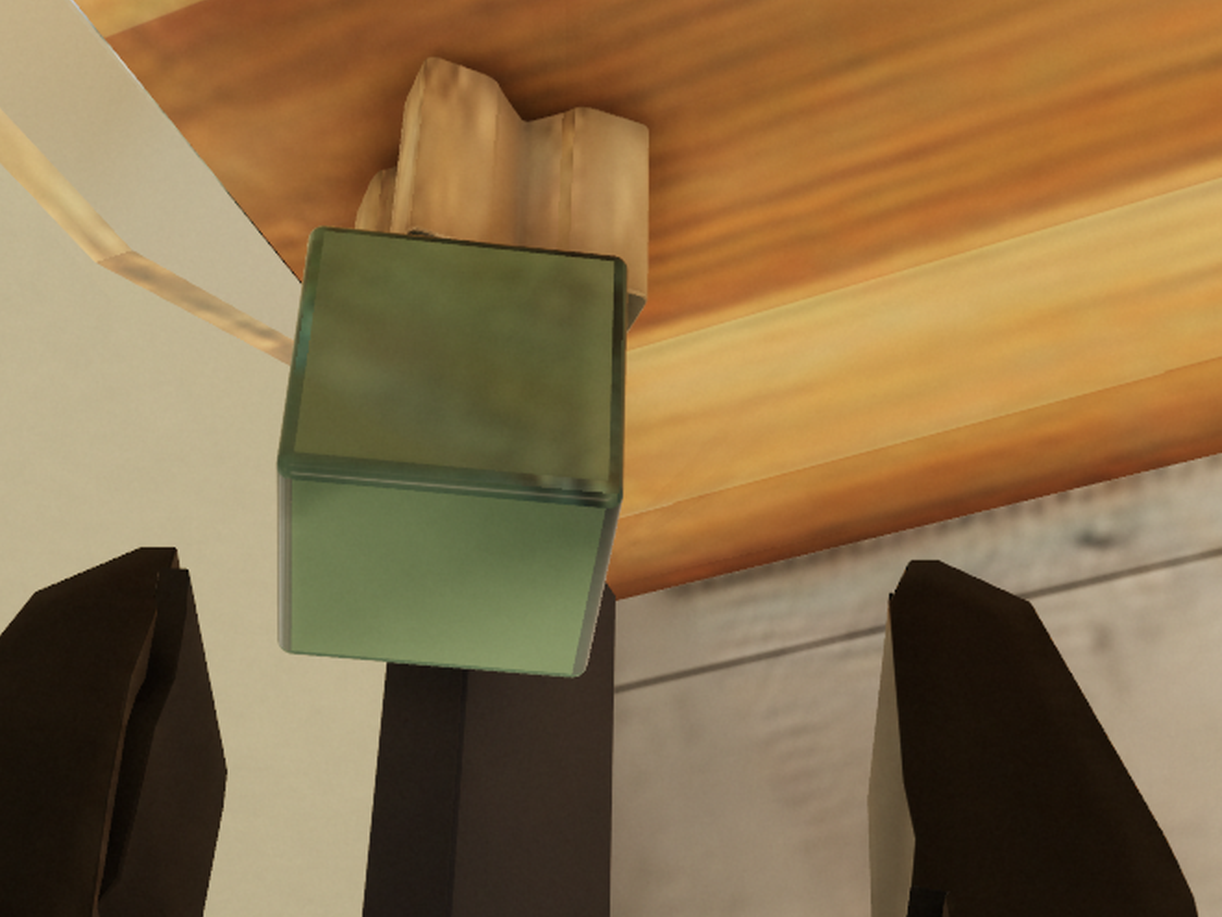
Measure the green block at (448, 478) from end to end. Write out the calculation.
Actual size ≈ 4.0 cm
Opposite edges: (430, 665), (473, 240)
Size in the image = √((473 - 430)² + (665 - 240)²) = 427 px
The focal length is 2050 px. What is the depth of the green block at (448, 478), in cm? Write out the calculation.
Depth = focal length · actual size / size in the image = 2050 · 4.0 / 427 = 19.2 cm
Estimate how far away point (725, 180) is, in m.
0.218
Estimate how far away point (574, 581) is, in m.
0.184
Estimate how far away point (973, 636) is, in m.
0.147
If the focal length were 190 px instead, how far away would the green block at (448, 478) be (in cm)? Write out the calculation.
Depth = focal length · actual size / size in the image = 190 · 4.0 / 427 = 1.8 cm
